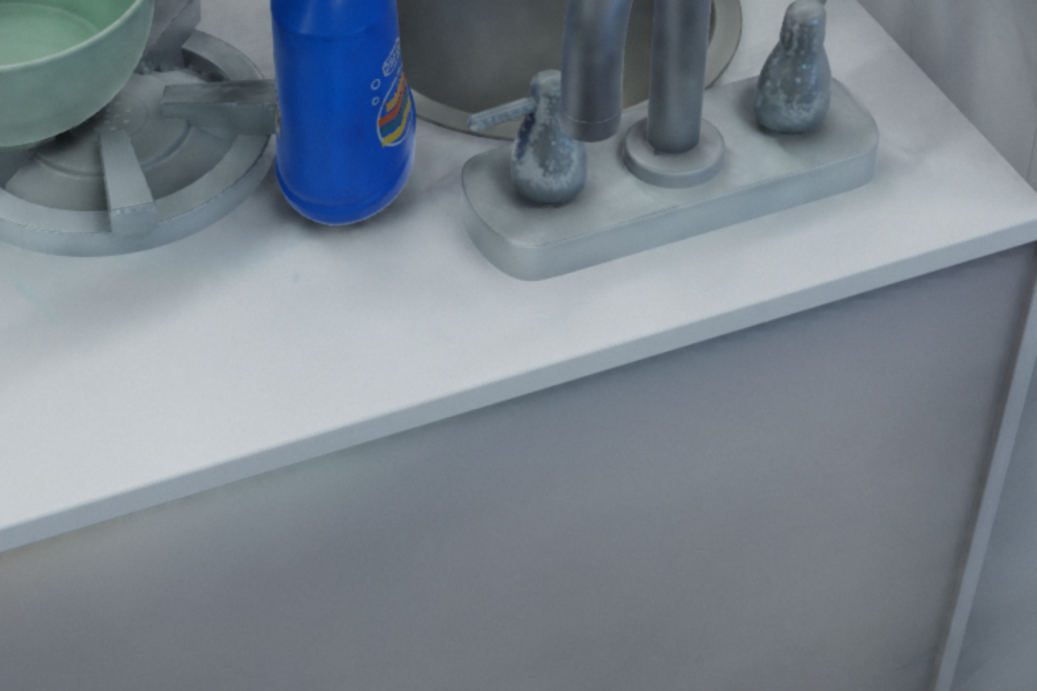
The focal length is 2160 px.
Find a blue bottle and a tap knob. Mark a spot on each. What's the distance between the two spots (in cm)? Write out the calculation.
Blue bottle: pixel (341, 131), depth ≈ 75.4 cm
Tap knob: pixel (800, 71), depth ≈ 78.0 cm
Offset in the image plane ≈ 16.7 cm
Depth offset = 78.0 - 75.4 = 2.6 cm
Total distance = √(offset in the image plane² + depth offset²) = √(16.7² + 2.6²) = 16.9 cm
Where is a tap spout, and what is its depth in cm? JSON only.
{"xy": [676, 25], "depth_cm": 74.3}
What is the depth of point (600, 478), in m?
0.807
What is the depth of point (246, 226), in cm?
80.0
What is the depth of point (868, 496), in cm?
87.9
